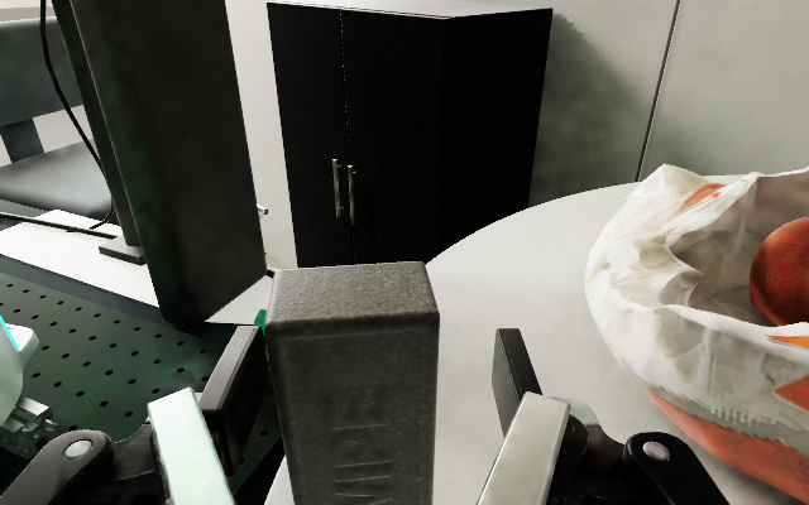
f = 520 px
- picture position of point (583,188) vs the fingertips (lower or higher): Higher
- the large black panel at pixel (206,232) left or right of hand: Left
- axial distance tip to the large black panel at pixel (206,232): 28.4 centimeters
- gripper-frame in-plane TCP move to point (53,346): Left 29.4 centimeters, down 17.0 centimeters
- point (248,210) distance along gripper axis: 33.4 centimeters
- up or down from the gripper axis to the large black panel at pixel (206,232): Down
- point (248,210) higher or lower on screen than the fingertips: Higher
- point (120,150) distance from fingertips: 32.9 centimeters
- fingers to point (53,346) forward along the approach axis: 22.7 centimeters
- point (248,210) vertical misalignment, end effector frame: Down 8.6 centimeters
